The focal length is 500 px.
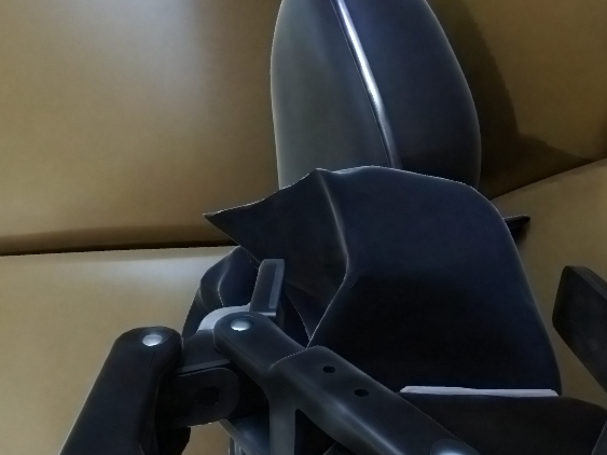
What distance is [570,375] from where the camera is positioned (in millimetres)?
182

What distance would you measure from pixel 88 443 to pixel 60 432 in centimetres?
36.2

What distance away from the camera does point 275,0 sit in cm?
46.9

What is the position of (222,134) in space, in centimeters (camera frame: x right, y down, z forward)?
(-6.7, -7.9, 42.9)

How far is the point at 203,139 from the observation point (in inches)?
16.71

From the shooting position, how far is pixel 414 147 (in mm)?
202

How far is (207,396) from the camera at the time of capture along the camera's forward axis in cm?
10.7

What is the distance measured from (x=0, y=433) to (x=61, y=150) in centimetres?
22.8

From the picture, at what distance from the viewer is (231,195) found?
43.2 cm

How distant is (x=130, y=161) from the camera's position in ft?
1.376

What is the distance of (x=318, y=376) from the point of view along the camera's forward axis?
86 mm

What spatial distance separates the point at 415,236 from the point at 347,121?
97 mm

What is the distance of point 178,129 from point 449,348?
1.093 ft

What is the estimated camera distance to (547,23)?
203mm

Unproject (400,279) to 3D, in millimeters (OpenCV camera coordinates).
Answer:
(27, 15, 137)

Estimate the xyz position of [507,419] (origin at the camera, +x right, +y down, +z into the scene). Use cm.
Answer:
(3.5, 3.3, 8.4)
